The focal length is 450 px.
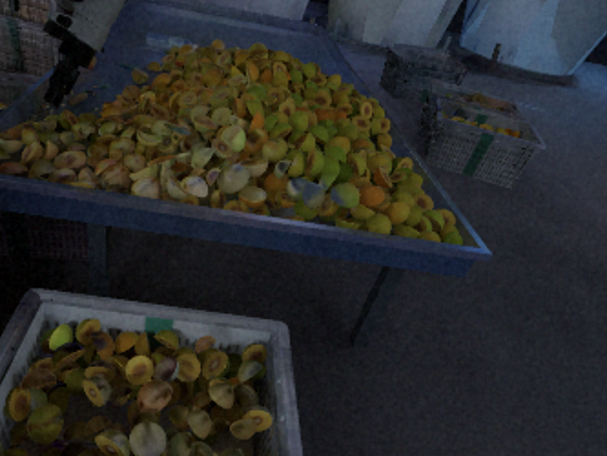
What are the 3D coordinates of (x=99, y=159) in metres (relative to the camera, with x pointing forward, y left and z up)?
(0.963, 0.462, 0.151)

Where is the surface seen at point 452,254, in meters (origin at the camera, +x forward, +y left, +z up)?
(1.013, -0.301, -0.061)

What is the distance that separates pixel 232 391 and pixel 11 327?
41.5 cm

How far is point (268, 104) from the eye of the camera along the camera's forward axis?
3.751 feet

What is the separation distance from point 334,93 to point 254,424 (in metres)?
1.11

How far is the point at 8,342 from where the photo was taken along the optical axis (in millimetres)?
707

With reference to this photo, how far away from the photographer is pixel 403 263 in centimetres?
103.5

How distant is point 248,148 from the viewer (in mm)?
1015

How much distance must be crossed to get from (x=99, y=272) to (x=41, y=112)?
48.9 centimetres

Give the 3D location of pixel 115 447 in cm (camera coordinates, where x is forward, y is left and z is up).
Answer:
(63.2, 29.0, -33.6)

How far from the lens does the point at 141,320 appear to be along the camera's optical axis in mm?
873

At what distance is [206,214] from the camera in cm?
88.2

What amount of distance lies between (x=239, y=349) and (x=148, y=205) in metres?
0.36

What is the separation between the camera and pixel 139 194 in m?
0.87

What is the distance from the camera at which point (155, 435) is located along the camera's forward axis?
0.67 m

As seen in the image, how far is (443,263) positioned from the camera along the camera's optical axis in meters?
1.05
